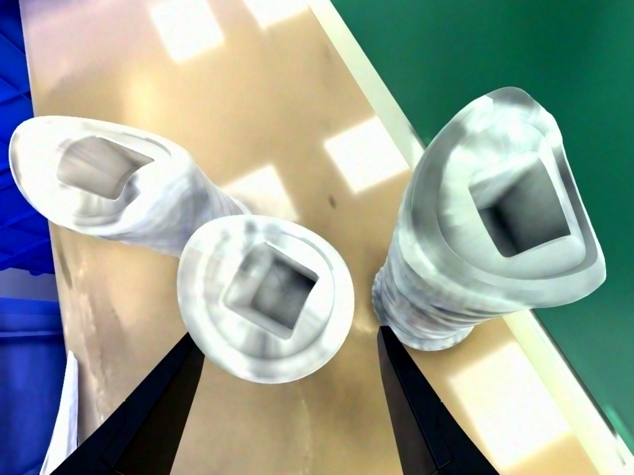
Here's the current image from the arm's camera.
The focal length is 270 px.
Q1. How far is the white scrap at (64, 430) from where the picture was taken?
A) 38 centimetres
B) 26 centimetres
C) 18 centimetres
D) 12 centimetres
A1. C)

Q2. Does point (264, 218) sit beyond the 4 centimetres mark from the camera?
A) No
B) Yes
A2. B)

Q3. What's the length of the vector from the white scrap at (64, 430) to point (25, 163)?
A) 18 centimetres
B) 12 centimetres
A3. A)

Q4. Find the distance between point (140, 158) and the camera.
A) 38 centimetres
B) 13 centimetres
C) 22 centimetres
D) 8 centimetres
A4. B)

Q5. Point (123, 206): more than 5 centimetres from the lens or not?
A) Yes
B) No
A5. A)

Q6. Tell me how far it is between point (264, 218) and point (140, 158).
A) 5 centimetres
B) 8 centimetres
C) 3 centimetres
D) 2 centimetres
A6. B)

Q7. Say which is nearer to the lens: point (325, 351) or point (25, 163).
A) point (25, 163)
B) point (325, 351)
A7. B)

